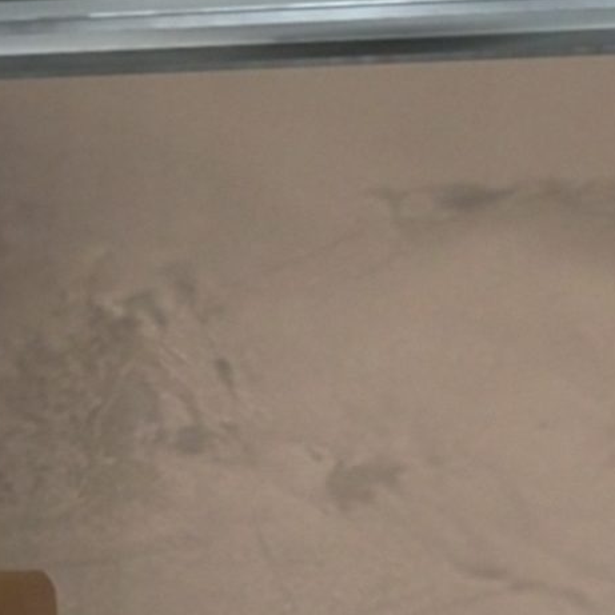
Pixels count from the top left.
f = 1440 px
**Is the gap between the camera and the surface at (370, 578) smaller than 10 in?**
no

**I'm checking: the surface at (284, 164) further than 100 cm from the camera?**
no

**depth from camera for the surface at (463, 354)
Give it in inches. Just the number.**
18.3

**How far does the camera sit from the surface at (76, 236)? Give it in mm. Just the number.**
507

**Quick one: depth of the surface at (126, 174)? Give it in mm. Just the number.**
520

